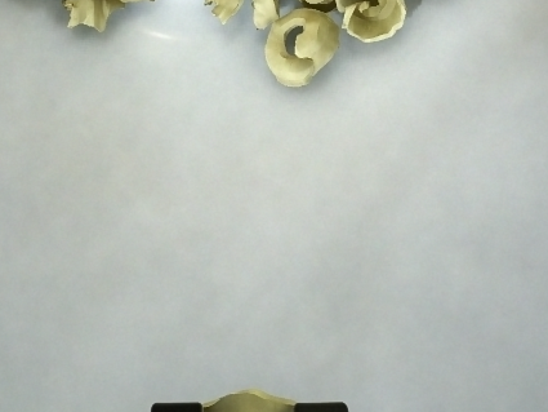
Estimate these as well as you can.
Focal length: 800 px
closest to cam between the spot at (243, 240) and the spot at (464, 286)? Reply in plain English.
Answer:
The spot at (464, 286), I think.
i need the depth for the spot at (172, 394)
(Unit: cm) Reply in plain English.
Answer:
I'd estimate 20.4 centimeters.
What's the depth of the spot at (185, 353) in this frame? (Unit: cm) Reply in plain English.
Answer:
Approximately 20.9 centimeters.
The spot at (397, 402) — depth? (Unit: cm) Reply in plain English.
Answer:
I'd say 18.5 centimeters.
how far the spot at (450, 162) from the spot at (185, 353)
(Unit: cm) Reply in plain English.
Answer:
It's about 8.4 centimeters.
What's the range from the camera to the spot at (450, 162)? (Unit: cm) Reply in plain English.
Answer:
Roughly 20.4 centimeters.
